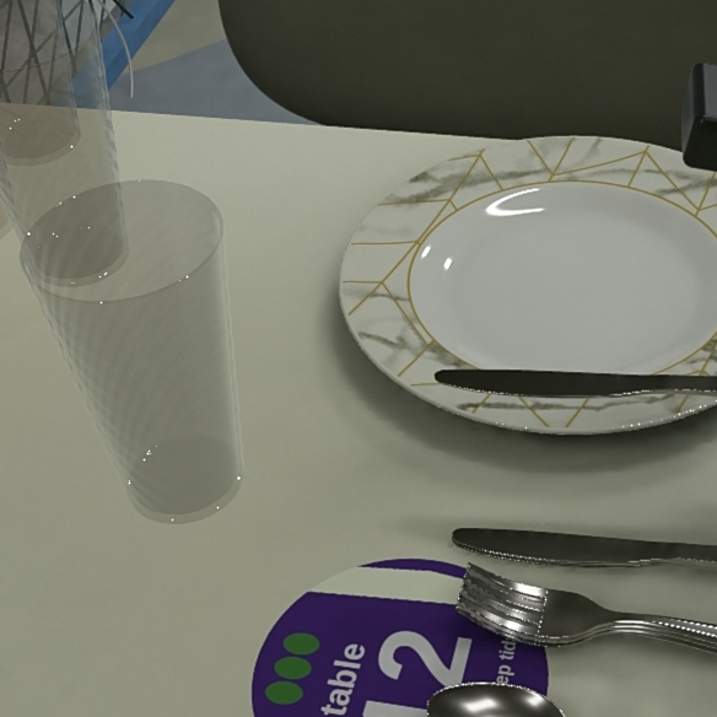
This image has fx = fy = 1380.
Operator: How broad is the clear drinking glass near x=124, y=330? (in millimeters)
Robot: 72 mm.
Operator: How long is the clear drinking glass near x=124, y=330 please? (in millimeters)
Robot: 158 mm.
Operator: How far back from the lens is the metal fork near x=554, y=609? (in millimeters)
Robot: 595 mm.
